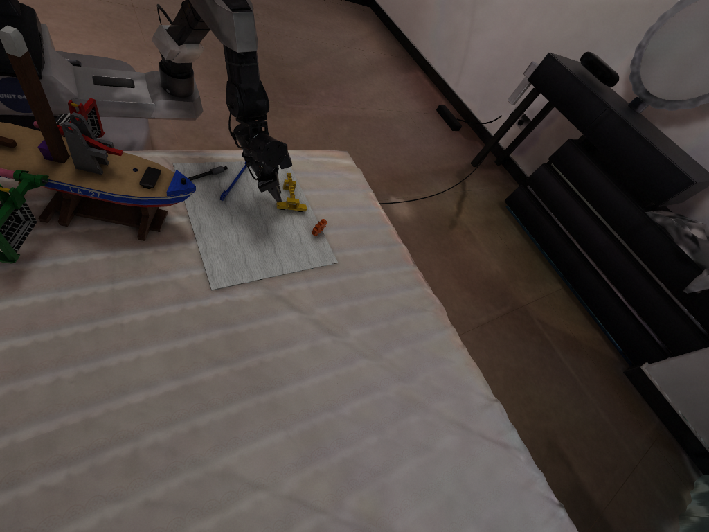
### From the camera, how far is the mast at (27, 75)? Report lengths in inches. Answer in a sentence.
Looking through the camera, the mast at (27, 75) is about 19.4 inches away.

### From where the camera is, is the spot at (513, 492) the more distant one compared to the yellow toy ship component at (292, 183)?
no

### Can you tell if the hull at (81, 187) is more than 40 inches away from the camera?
no

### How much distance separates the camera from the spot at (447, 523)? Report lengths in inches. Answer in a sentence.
Looking through the camera, the spot at (447, 523) is about 25.6 inches away.

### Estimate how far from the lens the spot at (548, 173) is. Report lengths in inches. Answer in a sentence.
In this image, the depth of the spot at (548, 173) is roughly 75.6 inches.

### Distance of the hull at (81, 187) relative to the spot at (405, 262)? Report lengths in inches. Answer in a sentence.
The Euclidean distance from the spot at (405, 262) to the hull at (81, 187) measures 31.1 inches.

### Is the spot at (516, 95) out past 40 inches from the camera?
yes

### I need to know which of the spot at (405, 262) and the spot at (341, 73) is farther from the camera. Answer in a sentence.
Of the spot at (405, 262) and the spot at (341, 73), the more remote from the camera is the spot at (341, 73).

